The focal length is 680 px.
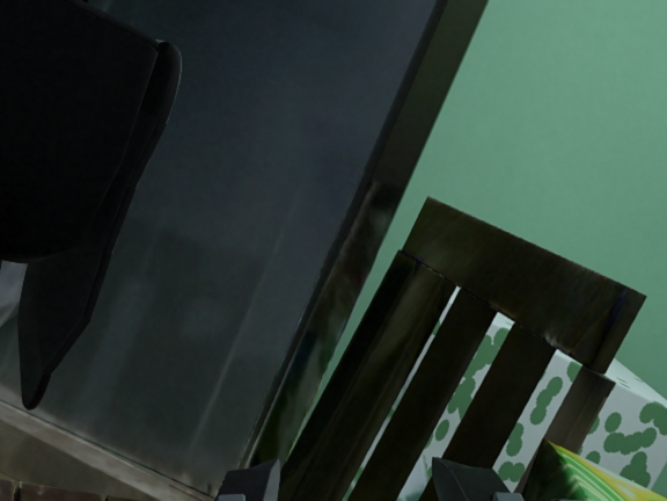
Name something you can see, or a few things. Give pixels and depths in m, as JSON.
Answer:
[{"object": "wooden chair", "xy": [328, 448], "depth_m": 0.744}]

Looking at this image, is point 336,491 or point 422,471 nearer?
point 336,491

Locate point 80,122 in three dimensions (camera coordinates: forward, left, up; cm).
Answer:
(29.1, 10.8, 5.5)

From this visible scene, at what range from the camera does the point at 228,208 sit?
0.931 metres

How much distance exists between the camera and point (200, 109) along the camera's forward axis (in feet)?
3.022

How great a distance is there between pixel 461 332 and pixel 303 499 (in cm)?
27.6

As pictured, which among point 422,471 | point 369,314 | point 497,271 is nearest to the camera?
point 497,271

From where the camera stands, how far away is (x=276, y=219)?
0.926 m

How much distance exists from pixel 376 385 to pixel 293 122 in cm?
38.4

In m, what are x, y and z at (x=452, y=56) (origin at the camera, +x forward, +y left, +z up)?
(0.907, -0.157, 0.257)

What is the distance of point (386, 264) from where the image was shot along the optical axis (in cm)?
159.8

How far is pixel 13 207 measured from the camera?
29.0 centimetres

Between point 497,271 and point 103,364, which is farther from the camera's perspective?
point 103,364

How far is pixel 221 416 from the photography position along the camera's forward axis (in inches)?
37.80

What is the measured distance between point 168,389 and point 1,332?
0.256 meters

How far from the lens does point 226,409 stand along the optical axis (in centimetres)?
95.9

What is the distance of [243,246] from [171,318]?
145mm

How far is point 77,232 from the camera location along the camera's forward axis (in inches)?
12.51
